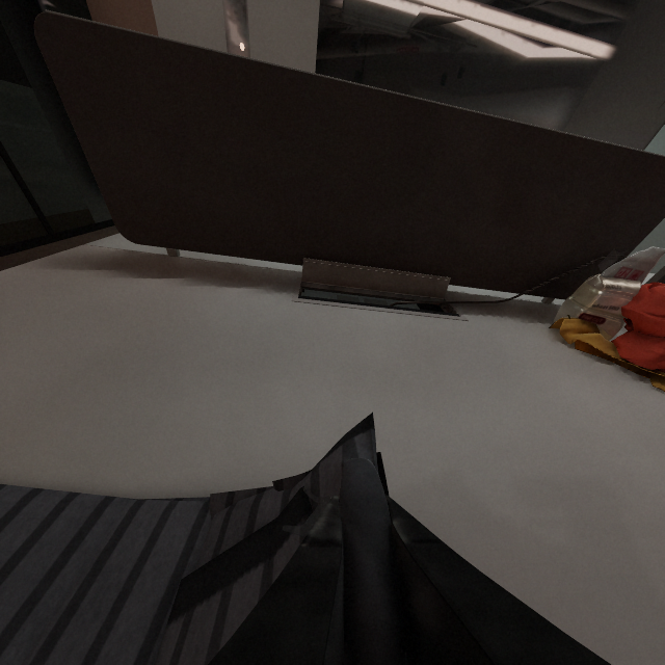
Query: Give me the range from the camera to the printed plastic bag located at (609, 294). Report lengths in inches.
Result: About 17.9 in.
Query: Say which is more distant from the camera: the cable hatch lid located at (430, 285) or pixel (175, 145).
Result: The cable hatch lid located at (430, 285).
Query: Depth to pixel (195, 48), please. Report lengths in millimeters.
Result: About 332 mm.
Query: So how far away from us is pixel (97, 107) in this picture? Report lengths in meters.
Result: About 0.366 m.
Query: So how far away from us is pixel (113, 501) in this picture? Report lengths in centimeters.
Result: About 15.8 cm.
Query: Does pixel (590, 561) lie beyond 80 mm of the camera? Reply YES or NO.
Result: YES.
